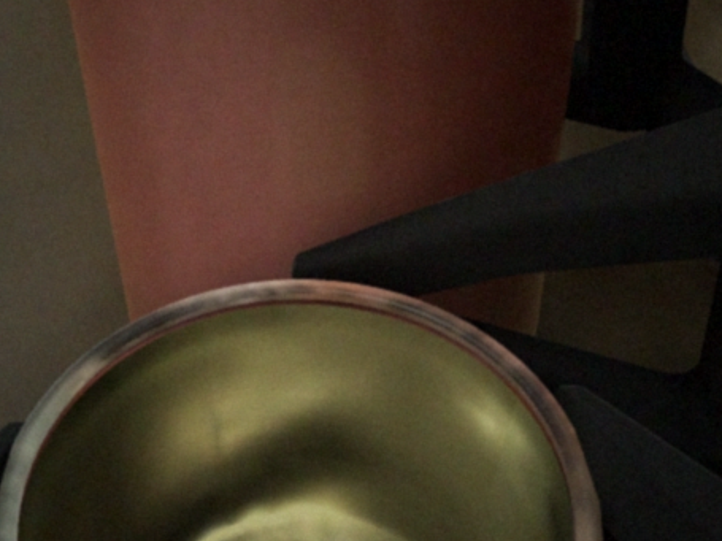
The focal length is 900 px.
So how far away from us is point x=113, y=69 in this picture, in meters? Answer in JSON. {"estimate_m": 0.125}
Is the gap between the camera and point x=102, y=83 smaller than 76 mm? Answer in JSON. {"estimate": false}
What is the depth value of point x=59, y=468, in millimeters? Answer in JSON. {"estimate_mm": 107}
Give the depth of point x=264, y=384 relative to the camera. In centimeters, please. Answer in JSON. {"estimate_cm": 13.0}
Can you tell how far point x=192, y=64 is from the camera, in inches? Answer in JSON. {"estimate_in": 4.5}
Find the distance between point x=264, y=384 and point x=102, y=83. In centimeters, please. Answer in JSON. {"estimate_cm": 5.0}
